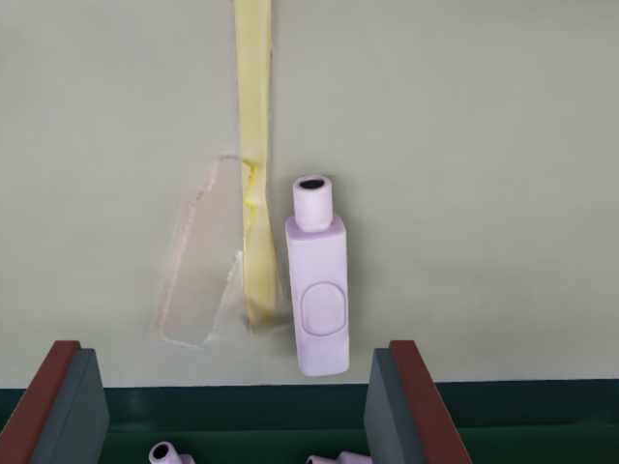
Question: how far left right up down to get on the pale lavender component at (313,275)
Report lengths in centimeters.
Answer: 1.8 to the right / 0.0 up

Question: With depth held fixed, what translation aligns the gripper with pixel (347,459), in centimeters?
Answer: 3.6 to the right / 9.1 down

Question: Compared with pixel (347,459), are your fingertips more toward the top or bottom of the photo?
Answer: top

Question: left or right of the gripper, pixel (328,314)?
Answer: right

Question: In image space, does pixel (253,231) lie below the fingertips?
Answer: no

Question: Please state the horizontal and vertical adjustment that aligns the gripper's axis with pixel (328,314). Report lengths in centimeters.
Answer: 2.2 to the right / 1.1 down

